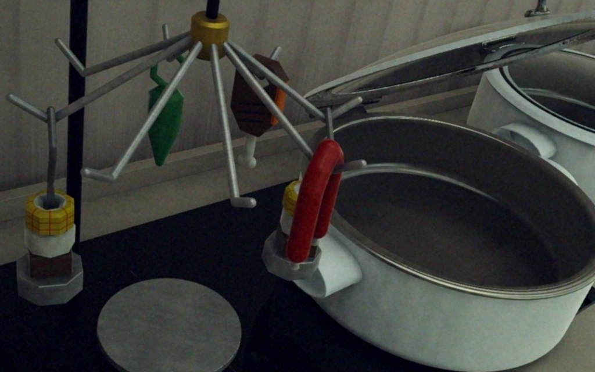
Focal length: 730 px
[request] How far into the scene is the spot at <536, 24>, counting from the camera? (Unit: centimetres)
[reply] 55.3cm
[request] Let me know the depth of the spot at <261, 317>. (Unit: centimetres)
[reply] 70.9cm
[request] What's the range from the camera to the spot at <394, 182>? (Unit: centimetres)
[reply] 89.1cm
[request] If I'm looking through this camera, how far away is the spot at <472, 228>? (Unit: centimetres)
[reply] 84.1cm
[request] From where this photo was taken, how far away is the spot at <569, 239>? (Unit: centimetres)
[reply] 80.7cm
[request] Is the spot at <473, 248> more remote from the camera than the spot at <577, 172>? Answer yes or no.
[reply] No
